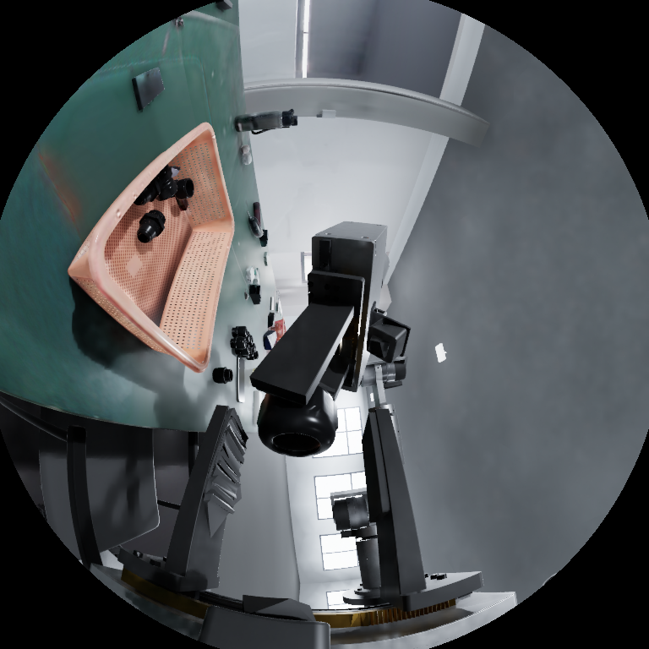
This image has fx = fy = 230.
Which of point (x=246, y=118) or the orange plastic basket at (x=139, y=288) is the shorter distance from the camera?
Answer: It's the orange plastic basket at (x=139, y=288).
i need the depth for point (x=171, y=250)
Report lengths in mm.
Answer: That's 348 millimetres.
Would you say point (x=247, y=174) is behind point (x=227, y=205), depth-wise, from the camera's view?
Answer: Yes.
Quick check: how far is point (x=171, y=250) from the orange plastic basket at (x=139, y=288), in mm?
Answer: That's roughly 118 millimetres.
